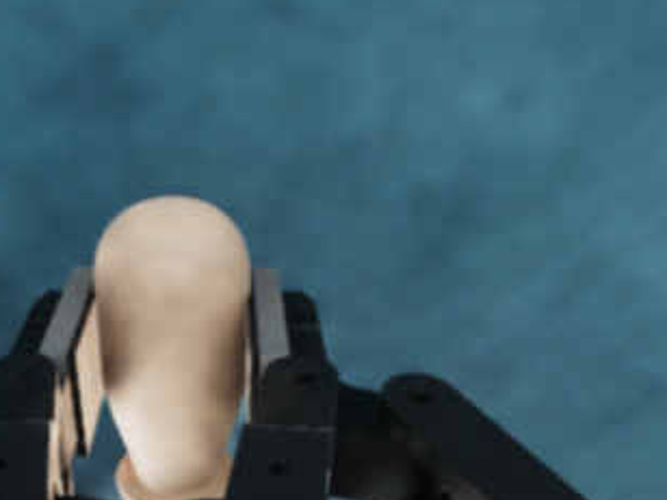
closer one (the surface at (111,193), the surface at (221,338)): the surface at (221,338)
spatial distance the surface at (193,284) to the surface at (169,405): 2.5 centimetres
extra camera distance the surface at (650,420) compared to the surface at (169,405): 19.4 centimetres
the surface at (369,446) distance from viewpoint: 12.7 centimetres
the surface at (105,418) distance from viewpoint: 31.4 centimetres
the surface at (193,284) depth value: 14.4 centimetres
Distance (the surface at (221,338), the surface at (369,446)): 3.8 centimetres
